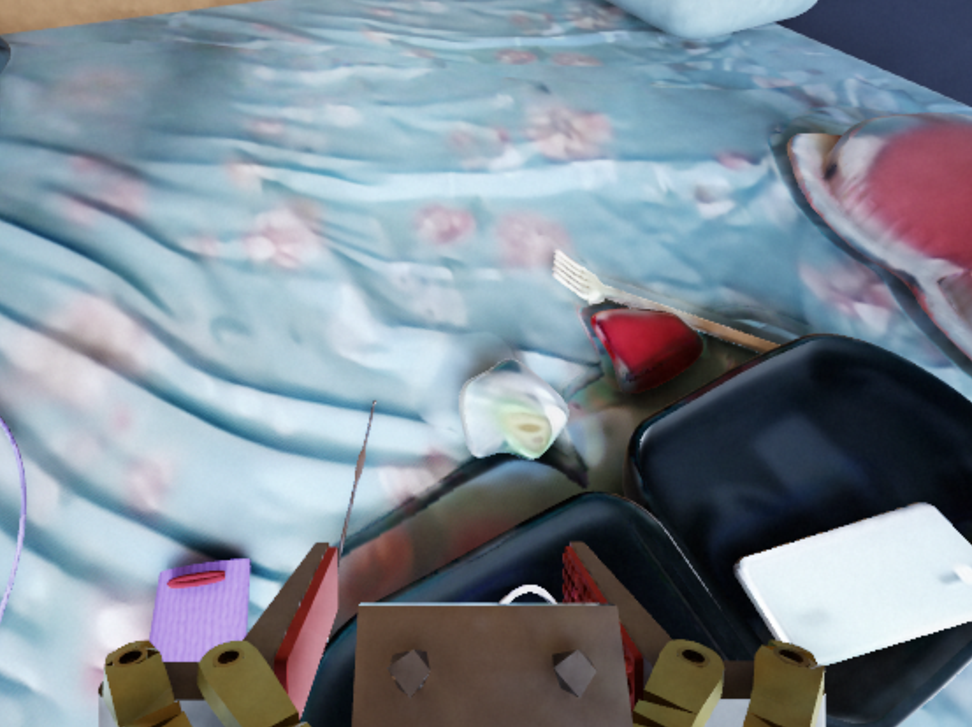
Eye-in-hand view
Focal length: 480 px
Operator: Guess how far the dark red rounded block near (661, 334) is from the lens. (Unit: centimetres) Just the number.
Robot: 42.7
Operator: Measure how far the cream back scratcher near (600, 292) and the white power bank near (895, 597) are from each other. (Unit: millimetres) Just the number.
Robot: 294
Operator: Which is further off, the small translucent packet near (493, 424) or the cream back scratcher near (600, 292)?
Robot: cream back scratcher
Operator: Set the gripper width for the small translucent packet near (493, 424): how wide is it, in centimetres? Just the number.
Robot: 8.1
